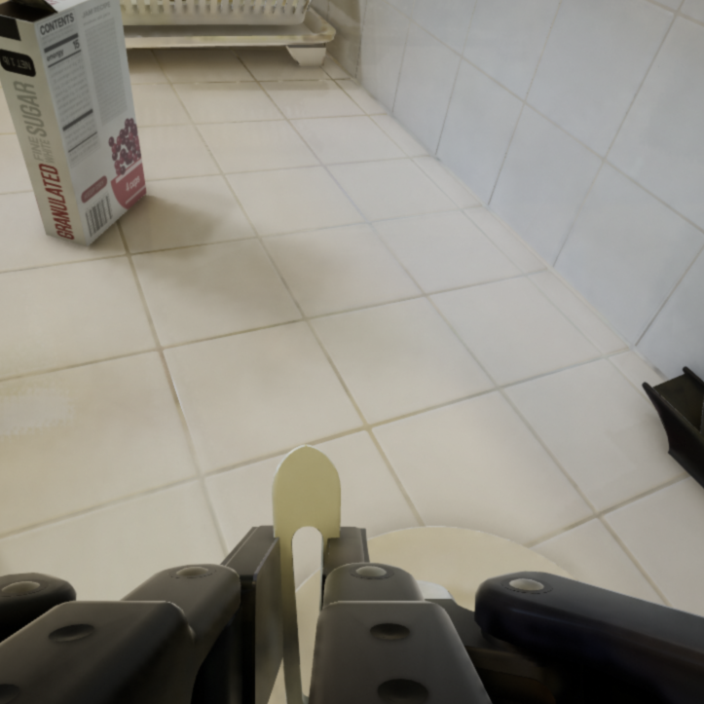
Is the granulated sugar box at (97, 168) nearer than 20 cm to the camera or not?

No

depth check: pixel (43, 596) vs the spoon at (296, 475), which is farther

Probably the spoon at (296, 475).

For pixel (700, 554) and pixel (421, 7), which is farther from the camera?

Pixel (421, 7) is deeper.

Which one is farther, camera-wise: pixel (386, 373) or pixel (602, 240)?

Pixel (602, 240), by depth.

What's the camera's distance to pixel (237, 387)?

Looks like 39.1 cm.

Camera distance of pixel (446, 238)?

55.8 cm.

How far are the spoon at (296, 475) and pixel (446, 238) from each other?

Looks like 48.6 cm.

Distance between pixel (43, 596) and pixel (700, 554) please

That's roughly 39.4 cm.

